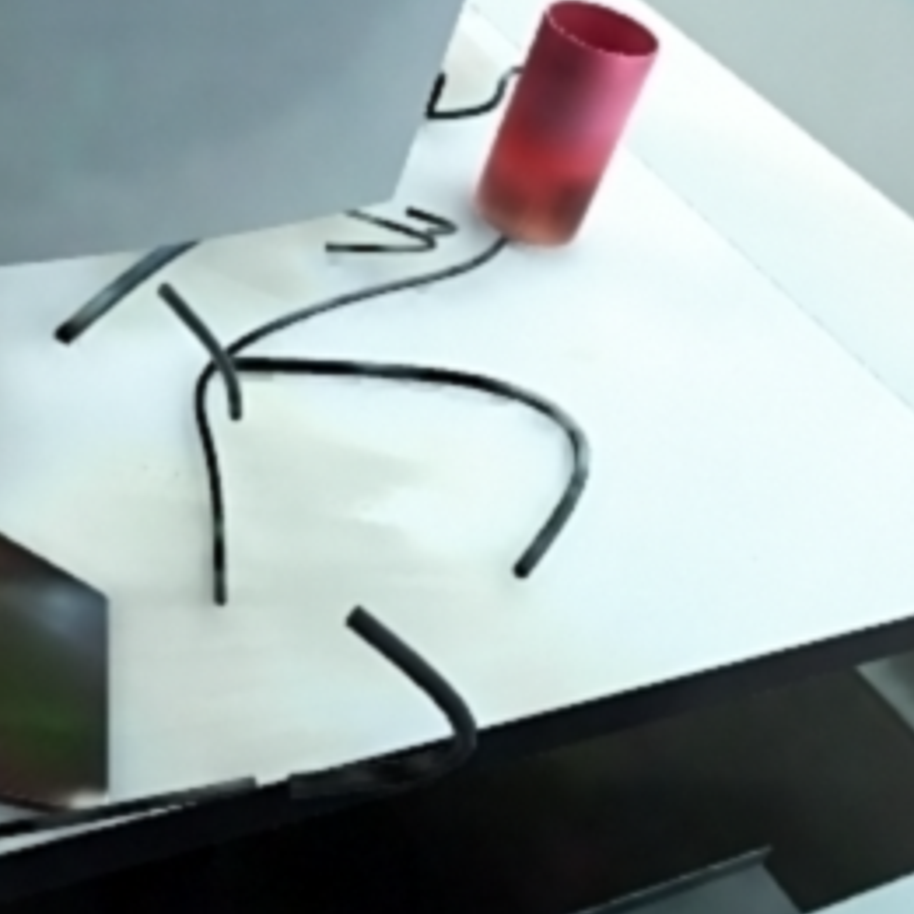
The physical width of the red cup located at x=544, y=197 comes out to 6.1 cm.
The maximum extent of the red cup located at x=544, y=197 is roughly 13.2 cm.
